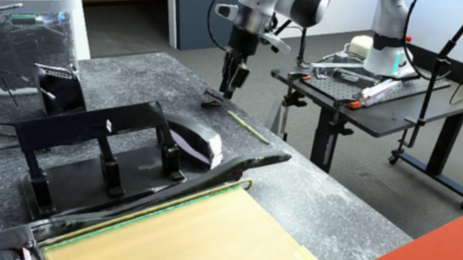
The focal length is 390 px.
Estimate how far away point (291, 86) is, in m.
1.520
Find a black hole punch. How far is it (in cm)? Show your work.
Pixel: (114, 174)
Edge pixels: (93, 110), (108, 208)
Size in the image = √((108 - 93)² + (208 - 110)²) = 99 px
Actual size ≈ 16.9 cm
Depth = focal length · actual size / size in the image = 390 · 16.9 / 99 = 66.6 cm
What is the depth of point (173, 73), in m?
1.198
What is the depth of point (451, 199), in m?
2.338
